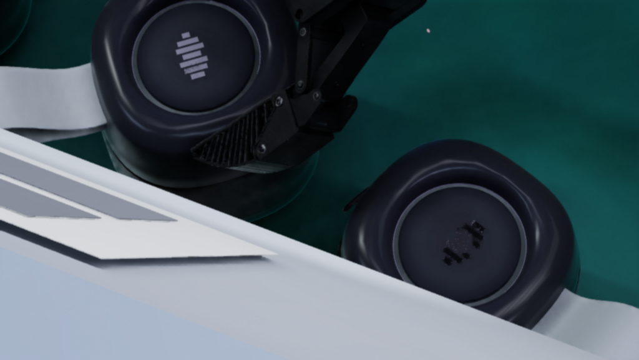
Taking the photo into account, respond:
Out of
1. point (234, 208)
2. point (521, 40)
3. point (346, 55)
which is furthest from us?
point (521, 40)

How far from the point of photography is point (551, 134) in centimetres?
142.8

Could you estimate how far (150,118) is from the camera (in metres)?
1.287

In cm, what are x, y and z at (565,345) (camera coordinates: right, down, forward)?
(9.1, 6.1, 94.5)

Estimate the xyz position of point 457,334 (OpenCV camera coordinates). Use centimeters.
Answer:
(4.4, 5.0, 82.6)

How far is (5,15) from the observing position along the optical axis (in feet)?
4.584

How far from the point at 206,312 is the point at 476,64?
32.68 inches

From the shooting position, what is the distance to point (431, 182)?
50.13 inches

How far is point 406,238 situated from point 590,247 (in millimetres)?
173

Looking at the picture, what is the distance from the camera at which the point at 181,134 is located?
4.214 ft

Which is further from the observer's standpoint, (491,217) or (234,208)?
(234,208)

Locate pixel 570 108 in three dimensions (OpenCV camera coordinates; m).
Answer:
(0.140, -0.040, 1.434)

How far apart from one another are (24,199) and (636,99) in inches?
30.38

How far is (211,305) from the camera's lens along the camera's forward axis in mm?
648

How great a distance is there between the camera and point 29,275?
606 millimetres

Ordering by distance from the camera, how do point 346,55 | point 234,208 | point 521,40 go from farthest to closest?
point 521,40, point 234,208, point 346,55

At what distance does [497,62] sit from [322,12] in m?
0.254

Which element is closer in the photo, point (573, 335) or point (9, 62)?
point (573, 335)

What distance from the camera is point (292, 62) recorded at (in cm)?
129.8

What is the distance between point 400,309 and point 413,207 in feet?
1.412

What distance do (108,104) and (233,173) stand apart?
0.242 feet

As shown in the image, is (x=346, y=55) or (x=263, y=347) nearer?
(x=263, y=347)

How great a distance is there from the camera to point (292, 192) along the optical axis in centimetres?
137.7
